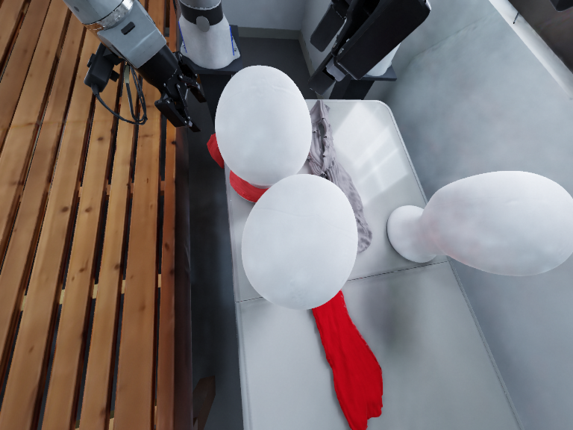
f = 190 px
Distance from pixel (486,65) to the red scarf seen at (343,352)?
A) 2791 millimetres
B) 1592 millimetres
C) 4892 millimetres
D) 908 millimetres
D)
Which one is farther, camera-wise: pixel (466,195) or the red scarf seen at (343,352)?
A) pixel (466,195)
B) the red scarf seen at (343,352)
B)
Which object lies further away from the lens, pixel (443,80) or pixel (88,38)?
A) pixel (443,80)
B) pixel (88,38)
B)
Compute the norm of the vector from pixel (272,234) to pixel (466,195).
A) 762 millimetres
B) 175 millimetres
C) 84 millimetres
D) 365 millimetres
D)
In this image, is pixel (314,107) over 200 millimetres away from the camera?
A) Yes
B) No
A)
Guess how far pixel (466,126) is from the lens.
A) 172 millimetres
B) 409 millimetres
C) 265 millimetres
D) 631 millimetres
D)
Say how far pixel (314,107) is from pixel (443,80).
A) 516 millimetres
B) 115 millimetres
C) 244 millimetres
A)
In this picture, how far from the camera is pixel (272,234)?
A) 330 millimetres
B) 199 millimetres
B)
